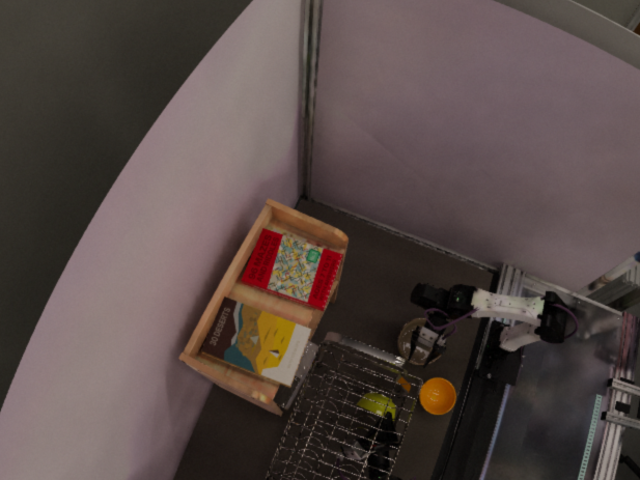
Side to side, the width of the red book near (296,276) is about 0.188 m.
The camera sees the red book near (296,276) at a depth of 0.985 m.
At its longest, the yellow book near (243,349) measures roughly 0.200 m.
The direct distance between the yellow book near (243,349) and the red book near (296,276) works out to 0.195 m.
